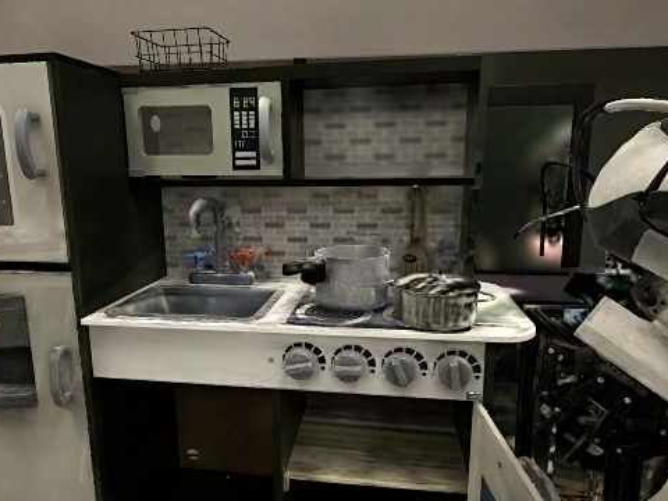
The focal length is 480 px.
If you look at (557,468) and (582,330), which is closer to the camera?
(582,330)

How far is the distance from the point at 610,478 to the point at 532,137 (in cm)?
76.7

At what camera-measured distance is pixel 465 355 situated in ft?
2.142

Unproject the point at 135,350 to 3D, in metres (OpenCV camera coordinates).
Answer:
(-0.303, 0.152, 0.715)

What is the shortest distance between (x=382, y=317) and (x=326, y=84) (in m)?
0.406

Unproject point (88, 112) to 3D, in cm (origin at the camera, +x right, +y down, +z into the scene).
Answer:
(-37.3, -21.0, 70.8)

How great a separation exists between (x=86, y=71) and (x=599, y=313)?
736 mm

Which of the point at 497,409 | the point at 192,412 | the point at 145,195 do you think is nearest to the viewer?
the point at 145,195

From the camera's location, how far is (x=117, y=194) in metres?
0.789

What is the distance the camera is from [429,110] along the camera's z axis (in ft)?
2.800

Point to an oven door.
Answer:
[486,443]

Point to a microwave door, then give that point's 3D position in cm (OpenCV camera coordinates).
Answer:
(195, 118), at (-23.3, -22.1, 79.2)

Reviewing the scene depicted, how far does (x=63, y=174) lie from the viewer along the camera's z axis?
2.194 ft

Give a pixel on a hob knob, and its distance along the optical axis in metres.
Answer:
(458,372), 0.647 metres

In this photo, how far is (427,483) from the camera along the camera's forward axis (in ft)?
2.434

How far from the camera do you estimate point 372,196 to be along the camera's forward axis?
2.931 ft

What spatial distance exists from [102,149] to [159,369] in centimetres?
35.8

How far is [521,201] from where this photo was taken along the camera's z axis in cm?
114.4

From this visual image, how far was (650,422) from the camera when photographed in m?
0.528

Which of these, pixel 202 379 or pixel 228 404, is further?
pixel 228 404

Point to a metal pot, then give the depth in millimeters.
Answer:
[434, 317], 635 millimeters

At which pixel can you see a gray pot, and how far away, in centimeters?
[347,281], 71.3 centimeters
